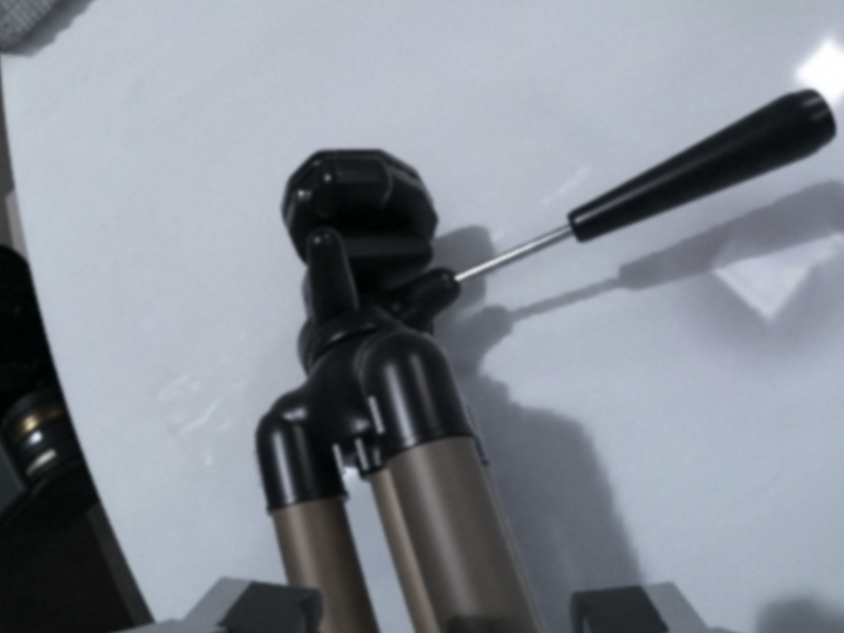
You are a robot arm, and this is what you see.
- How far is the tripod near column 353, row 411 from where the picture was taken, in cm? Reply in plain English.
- 15.2 cm.
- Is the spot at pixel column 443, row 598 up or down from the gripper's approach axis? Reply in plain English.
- The gripper should go down.
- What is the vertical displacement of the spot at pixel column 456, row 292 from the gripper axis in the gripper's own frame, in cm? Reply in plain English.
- Move 5.1 cm up.
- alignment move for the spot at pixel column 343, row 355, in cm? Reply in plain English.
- Correction is 2.9 cm left and 3.4 cm up.
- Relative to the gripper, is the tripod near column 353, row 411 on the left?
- yes
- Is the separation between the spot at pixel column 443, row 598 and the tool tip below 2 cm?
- no
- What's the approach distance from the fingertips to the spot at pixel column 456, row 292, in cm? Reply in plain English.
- Roughly 11.4 cm.
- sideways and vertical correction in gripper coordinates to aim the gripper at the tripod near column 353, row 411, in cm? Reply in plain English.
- Go 2.5 cm left and 2.0 cm up.
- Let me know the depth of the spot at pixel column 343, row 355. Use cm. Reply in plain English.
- I'd say 15.9 cm.
